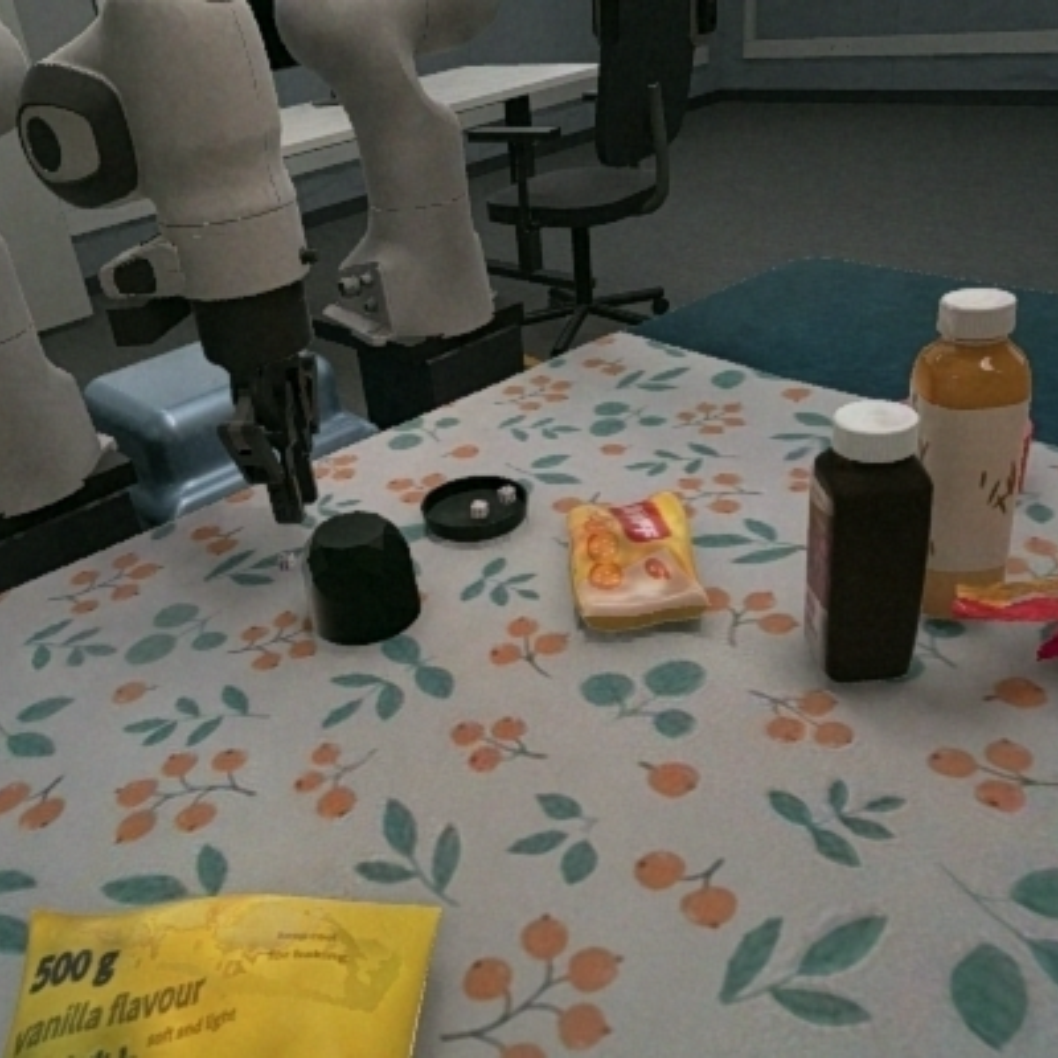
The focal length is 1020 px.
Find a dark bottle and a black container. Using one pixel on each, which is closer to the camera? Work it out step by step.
Dark bottle: at (858, 577), depth ≈ 53.8 cm
Black container: at (366, 607), depth ≈ 65.8 cm
Comparison: 53.8 < 65.8
Closer to the camera: dark bottle
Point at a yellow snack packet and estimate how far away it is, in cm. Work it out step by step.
Pixel: (651, 538)
Edge pixels: (571, 574), (692, 552)
Apparent size = √((692 - 571)² + (574 - 552)²) = 123 px
Actual size ≈ 8.1 cm
Depth = focal length · actual size / apparent size = 1020 · 8.1 / 123 = 67.2 cm
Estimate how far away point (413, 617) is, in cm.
68.6
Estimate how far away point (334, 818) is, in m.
0.539
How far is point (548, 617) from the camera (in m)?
0.673
